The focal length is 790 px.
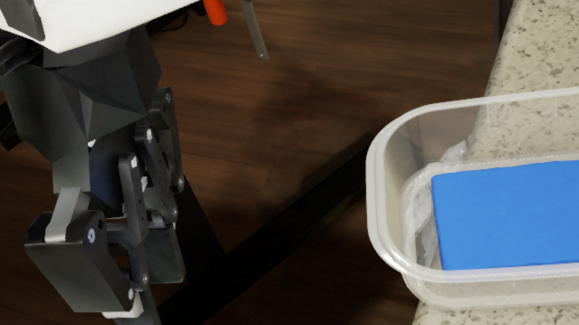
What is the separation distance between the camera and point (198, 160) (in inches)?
68.98

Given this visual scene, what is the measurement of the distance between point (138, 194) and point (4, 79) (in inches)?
3.06

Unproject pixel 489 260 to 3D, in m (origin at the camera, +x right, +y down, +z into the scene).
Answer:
(0.119, 0.058, 0.472)

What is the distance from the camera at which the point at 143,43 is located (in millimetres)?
350

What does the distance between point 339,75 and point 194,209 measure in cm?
67.3

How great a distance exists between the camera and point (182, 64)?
1956mm

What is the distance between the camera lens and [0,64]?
0.28 meters

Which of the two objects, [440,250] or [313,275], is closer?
[440,250]

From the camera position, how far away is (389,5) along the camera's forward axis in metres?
1.92

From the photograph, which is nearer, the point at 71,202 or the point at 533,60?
the point at 71,202

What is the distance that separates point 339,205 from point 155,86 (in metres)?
1.17

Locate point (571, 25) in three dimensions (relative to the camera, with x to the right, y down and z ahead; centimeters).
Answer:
(21.2, -10.3, 60.0)

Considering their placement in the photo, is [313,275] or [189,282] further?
[313,275]

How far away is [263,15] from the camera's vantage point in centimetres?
200.2

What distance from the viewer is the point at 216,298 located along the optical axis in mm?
1445

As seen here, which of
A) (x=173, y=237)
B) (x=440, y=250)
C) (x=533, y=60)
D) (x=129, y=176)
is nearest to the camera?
(x=129, y=176)

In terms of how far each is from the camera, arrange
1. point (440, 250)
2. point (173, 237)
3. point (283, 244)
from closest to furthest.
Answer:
point (173, 237) < point (440, 250) < point (283, 244)

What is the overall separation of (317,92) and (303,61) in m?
0.11

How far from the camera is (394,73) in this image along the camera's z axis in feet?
5.86

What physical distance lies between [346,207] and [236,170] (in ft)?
0.97

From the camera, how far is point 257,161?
1.71 m

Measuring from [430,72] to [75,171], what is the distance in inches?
59.08

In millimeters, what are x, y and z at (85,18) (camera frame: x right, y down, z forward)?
(-65, -46, 252)
